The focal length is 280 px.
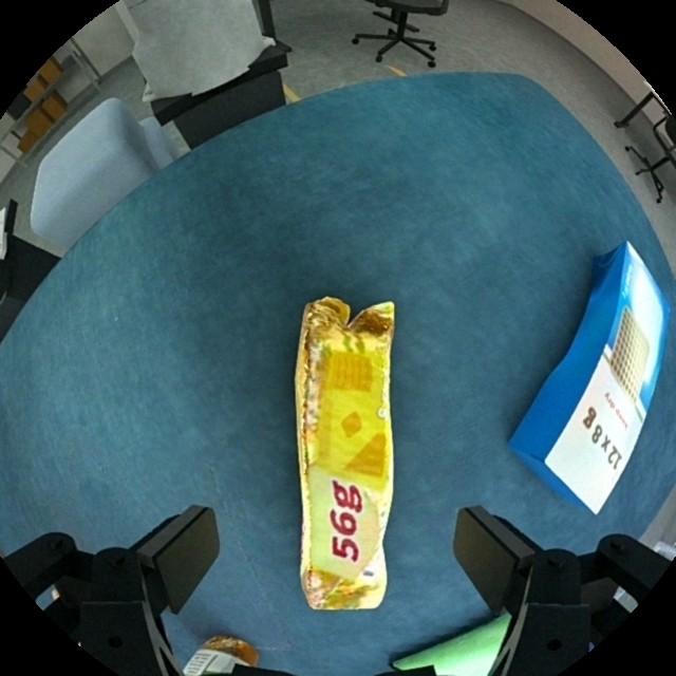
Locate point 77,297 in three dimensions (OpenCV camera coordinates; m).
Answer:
(-0.257, -0.040, 0.185)

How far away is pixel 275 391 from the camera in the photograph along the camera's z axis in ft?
0.58

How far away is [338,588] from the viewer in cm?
11.2

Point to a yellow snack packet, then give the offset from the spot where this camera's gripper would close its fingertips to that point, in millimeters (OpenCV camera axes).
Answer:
(355,396), offset (9, -42, 42)

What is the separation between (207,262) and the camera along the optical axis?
0.19 m

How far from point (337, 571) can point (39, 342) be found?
0.36m

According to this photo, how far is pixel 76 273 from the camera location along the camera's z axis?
0.19 metres

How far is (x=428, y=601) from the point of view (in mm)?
153

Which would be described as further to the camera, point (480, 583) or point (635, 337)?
point (635, 337)

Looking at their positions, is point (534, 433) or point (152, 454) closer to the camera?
point (534, 433)

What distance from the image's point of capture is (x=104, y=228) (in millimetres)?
194

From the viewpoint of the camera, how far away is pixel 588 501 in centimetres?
11.4

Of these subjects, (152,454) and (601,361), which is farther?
(152,454)

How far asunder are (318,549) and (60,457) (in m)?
0.29

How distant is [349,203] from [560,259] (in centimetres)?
19.6

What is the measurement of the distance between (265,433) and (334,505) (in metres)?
0.07

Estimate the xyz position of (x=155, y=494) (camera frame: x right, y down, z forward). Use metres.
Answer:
(-0.148, 0.127, 0.166)

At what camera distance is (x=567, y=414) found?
129mm
